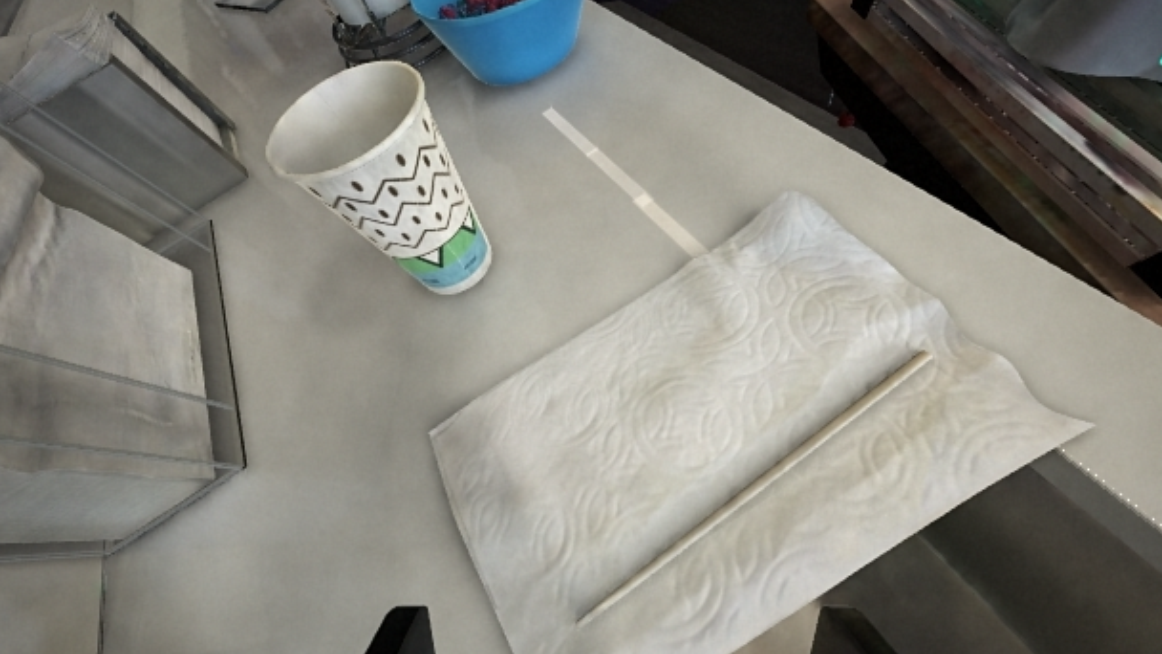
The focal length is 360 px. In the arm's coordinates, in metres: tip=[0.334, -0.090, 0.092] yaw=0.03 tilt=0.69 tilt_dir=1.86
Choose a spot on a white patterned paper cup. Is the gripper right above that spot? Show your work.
White patterned paper cup: pixel (364, 167)
Spot straight below the gripper: (633, 552)
Offset right in the image ≈ -0.108 m
Offset up in the image ≈ 0.167 m
Image right, in the arm's axes = (cos(yaw), sin(yaw)) = (cos(0.03), sin(0.03)) = (1.000, 0.030)
Image up, in the arm's axes = (-sin(yaw), cos(yaw)) = (-0.030, 1.000)
Move = offset right × image right + offset up × image up = -0.108 × (1.000, 0.030) + 0.167 × (-0.030, 1.000) = (-0.113, 0.164) m
New position = tip + move = (0.334, -0.090) + (-0.113, 0.164) = (0.221, 0.074) m
Distance to move = √((-0.113)² + 0.164²) = 0.199 m
Lined up (within 0.02 m)? 0.199 ≥ 0.02, so no
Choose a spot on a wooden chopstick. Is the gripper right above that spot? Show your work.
Wooden chopstick: pixel (706, 528)
Spot straight below the gripper: (633, 552)
Offset right in the image ≈ 0.036 m
Offset up in the image ≈ 0.011 m
Image right, in the arm's axes = (cos(yaw), sin(yaw)) = (cos(0.03), sin(0.03)) = (1.000, 0.030)
Image up, in the arm's axes = (-sin(yaw), cos(yaw)) = (-0.030, 1.000)
Move = offset right × image right + offset up × image up = 0.036 × (1.000, 0.030) + 0.011 × (-0.030, 1.000) = (0.036, 0.012) m
New position = tip + move = (0.334, -0.090) + (0.036, 0.012) = (0.370, -0.078) m
Distance to move = √(0.036² + 0.012²) = 0.038 m
Lined up (within 0.02 m)? 0.038 ≥ 0.02, so no
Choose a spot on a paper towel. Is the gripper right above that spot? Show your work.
Paper towel: pixel (685, 400)
Spot straight below the gripper: (633, 552)
Offset right in the image ≈ 0.034 m
Offset up in the image ≈ 0.076 m
Image right, in the arm's axes = (cos(yaw), sin(yaw)) = (cos(0.03), sin(0.03)) = (1.000, 0.030)
Image up, in the arm's axes = (-sin(yaw), cos(yaw)) = (-0.030, 1.000)
Move = offset right × image right + offset up × image up = 0.034 × (1.000, 0.030) + 0.076 × (-0.030, 1.000) = (0.032, 0.077) m
New position = tip + move = (0.334, -0.090) + (0.032, 0.077) = (0.366, -0.013) m
Distance to move = √(0.032² + 0.077²) = 0.083 m
Lined up (within 0.02 m)? 0.083 ≥ 0.02, so no
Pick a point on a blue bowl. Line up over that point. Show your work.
Blue bowl: pixel (537, 27)
Spot straight below the gripper: (633, 552)
Offset right in the image ≈ -0.054 m
Offset up in the image ≈ 0.408 m
Image right, in the arm's axes = (cos(yaw), sin(yaw)) = (cos(0.03), sin(0.03)) = (1.000, 0.030)
Image up, in the arm's axes = (-sin(yaw), cos(yaw)) = (-0.030, 1.000)
Move = offset right × image right + offset up × image up = -0.054 × (1.000, 0.030) + 0.408 × (-0.030, 1.000) = (-0.066, 0.406) m
New position = tip + move = (0.334, -0.090) + (-0.066, 0.406) = (0.268, 0.316) m
Distance to move = √((-0.066)² + 0.406²) = 0.411 m
Already lined up (within 0.02 m)? 0.411 ≥ 0.02, so no
